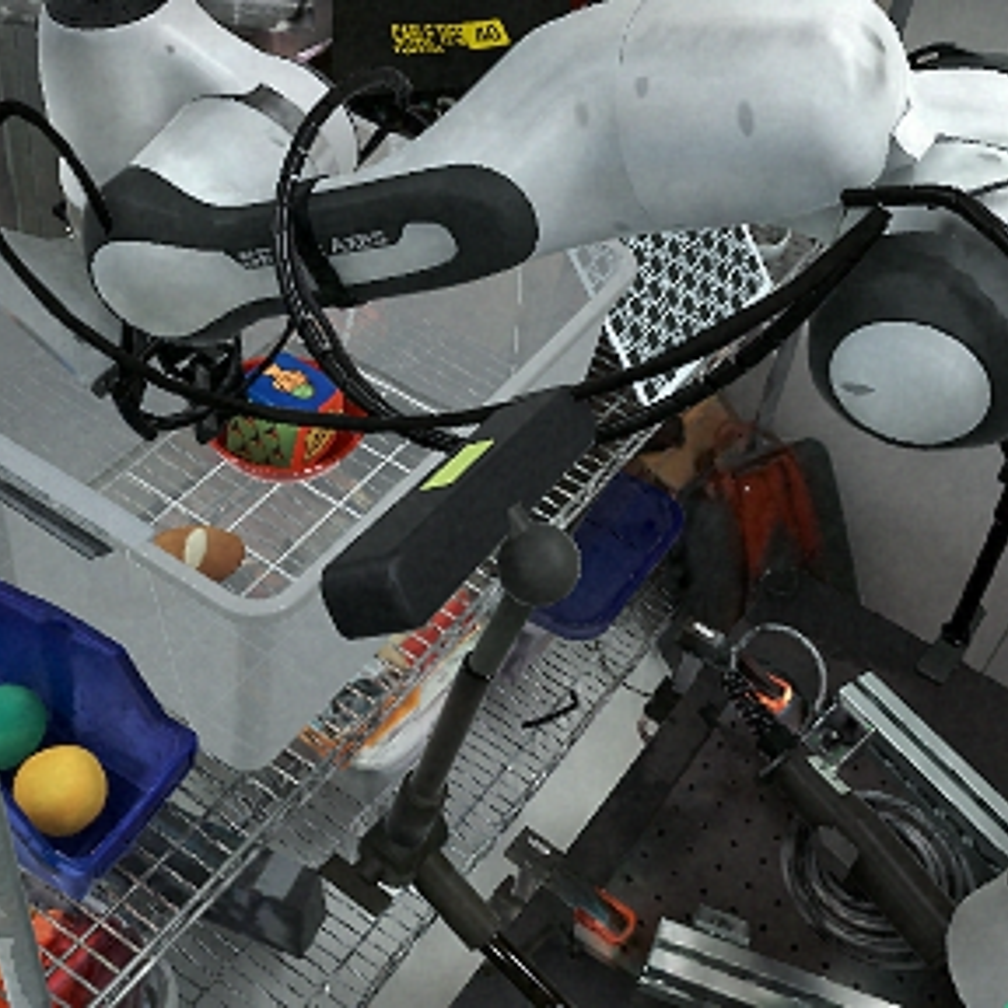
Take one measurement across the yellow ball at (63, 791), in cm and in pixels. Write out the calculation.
True size ≈ 6.5 cm
Edges: (38, 753), (86, 825)
Size in the image = √((86 − 38)² + (825 − 753)²) = 87 px
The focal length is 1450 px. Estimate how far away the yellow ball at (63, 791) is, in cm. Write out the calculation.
Distance from the camera = focal length × true size ÷ size in the image = 1450 × 6.5 ÷ 87 = 108.3 cm
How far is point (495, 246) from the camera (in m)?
0.674
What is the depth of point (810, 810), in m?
1.110
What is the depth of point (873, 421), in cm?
62.9
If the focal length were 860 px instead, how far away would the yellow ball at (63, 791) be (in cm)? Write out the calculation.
Distance from the camera = focal length × true size ÷ size in the image = 860 × 6.5 ÷ 87 = 64.3 cm
